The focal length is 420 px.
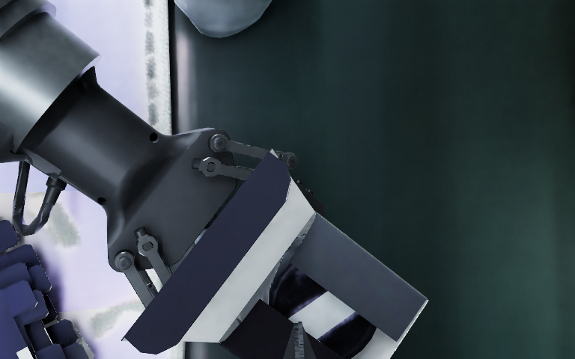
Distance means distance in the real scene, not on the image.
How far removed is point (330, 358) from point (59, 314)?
0.197 m

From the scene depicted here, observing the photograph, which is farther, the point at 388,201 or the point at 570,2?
the point at 570,2

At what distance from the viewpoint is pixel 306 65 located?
1.156ft

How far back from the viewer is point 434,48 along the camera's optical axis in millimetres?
378

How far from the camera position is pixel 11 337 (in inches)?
10.08

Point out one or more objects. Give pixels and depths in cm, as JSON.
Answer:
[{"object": "black carton", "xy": [253, 232], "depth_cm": 13.0}]

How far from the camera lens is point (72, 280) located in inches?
11.54

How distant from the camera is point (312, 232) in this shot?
0.205 metres

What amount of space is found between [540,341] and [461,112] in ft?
0.747

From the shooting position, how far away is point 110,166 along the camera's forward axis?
20.1 centimetres

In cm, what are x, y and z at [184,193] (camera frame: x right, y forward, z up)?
(-5.5, 22.7, -0.7)

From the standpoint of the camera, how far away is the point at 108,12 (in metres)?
0.300

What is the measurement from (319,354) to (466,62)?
301mm

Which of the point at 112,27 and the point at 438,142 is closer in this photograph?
the point at 112,27

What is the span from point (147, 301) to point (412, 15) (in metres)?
0.318

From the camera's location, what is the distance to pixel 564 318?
0.402 m

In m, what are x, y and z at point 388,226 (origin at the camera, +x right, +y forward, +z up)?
(0.087, 0.366, -0.041)
